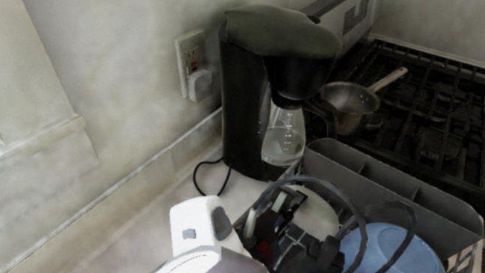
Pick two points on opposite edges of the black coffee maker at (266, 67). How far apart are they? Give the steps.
Real span ~ 35.4 cm
Endpoints: (225, 164), (292, 9)
Span in the image = sqrt((292 - 225)**2 + (164 - 9)**2) = 169 px
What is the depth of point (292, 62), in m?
0.474
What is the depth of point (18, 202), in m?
0.362
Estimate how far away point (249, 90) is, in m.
0.512
